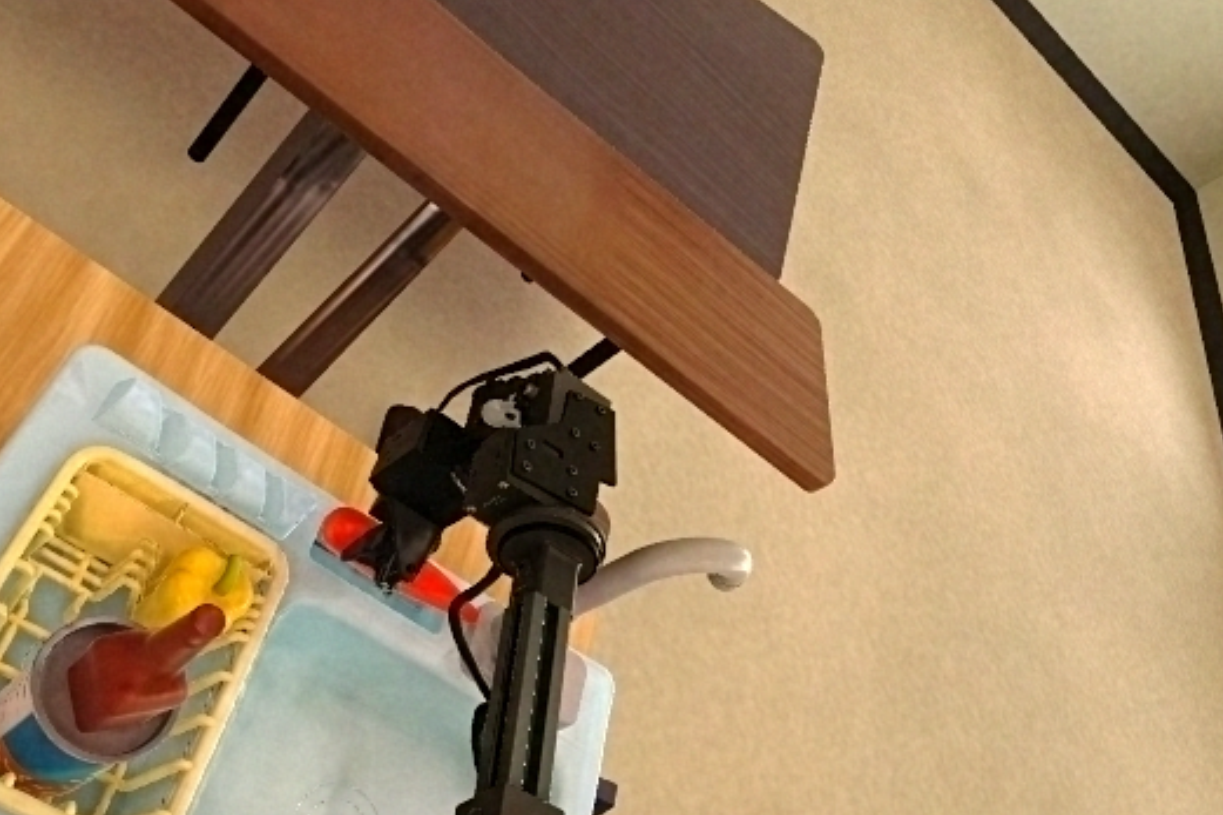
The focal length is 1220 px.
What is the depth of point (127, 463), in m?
0.62
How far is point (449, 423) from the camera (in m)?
0.60
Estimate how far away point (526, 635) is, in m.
0.47
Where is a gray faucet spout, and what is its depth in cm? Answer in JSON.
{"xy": [698, 555], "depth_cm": 65.1}
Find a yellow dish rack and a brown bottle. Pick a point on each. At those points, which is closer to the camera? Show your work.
Yellow dish rack: at (118, 506), depth ≈ 61.8 cm
Brown bottle: at (132, 668), depth ≈ 49.5 cm
Depths: 49.5 < 61.8
Closer to the camera: brown bottle
